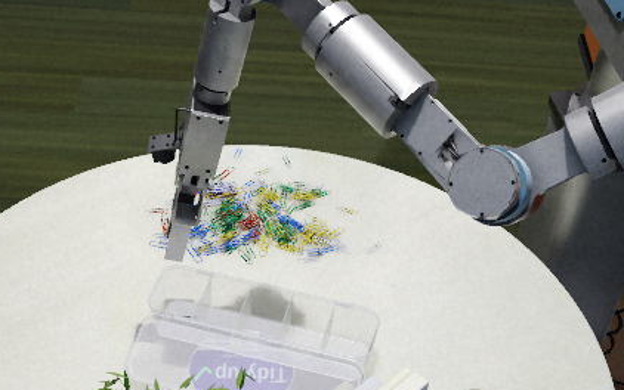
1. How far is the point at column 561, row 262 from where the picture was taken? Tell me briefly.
Approximately 149 cm.
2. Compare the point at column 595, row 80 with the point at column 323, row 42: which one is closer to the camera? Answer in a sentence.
I'd say the point at column 323, row 42.
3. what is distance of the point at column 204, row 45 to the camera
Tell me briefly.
105 cm, roughly.
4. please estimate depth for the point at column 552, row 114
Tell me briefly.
Roughly 148 cm.
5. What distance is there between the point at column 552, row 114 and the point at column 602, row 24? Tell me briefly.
About 24 cm apart.
